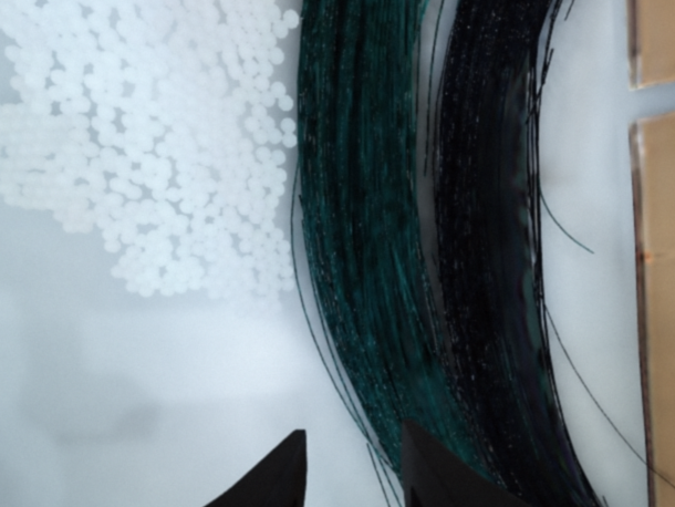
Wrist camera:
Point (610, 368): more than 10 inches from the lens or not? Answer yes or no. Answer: No.
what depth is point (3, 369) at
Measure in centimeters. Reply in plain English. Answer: Point (3, 369) lies at roughly 16.5 centimeters from the camera.
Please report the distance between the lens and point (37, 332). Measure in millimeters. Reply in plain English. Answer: The distance between the lens and point (37, 332) is 160 millimeters.
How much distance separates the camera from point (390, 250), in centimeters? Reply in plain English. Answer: Point (390, 250) sits 14.0 centimeters from the camera.
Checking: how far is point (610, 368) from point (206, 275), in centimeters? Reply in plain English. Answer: Between point (610, 368) and point (206, 275), the distance is 19.1 centimeters.
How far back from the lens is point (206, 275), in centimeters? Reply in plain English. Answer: The range from the camera to point (206, 275) is 15.2 centimeters.
